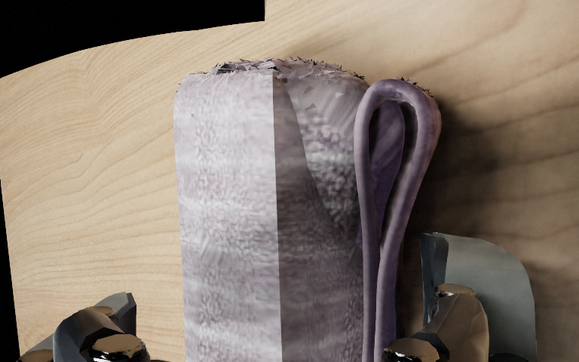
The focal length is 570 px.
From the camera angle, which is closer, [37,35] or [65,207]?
[37,35]

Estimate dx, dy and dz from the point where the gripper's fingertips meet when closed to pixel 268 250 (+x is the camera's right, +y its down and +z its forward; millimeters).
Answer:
(-2, -21, -14)

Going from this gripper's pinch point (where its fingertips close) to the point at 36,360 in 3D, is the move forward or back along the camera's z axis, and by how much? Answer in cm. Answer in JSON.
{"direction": "back", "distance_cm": 6.0}

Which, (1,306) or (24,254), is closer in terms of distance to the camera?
(24,254)

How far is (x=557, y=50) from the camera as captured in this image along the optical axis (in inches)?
5.35

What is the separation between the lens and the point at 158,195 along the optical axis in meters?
0.28

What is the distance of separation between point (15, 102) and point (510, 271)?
1.394ft

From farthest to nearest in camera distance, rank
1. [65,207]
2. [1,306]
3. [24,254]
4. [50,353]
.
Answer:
[1,306], [24,254], [65,207], [50,353]

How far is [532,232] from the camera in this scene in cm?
14.4

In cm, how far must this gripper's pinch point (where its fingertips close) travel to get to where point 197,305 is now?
2.5

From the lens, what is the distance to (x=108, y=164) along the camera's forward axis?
32.7cm

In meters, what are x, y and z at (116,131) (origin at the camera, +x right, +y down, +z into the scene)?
(-0.095, -0.027, 0.316)

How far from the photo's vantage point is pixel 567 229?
0.14m

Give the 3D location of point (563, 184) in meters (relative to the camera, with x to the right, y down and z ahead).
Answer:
(0.066, 0.001, 0.137)

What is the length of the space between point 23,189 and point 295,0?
0.33 metres

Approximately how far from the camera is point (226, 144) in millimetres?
158

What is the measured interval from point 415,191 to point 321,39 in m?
0.08

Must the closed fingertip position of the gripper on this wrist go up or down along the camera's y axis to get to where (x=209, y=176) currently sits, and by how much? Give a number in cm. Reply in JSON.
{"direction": "up", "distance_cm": 4.1}

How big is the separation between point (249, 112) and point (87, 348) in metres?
0.08

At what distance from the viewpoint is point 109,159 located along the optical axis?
32.5 centimetres

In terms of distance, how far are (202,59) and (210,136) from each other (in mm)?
96

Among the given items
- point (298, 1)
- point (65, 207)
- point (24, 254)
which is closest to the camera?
point (298, 1)

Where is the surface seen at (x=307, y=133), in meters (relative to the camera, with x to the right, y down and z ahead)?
(0.005, -0.013, 0.152)

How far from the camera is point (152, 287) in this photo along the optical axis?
11.70 inches

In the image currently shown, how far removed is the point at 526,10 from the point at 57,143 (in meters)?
0.32

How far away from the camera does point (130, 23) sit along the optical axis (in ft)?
0.06

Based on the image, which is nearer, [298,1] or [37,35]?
[37,35]
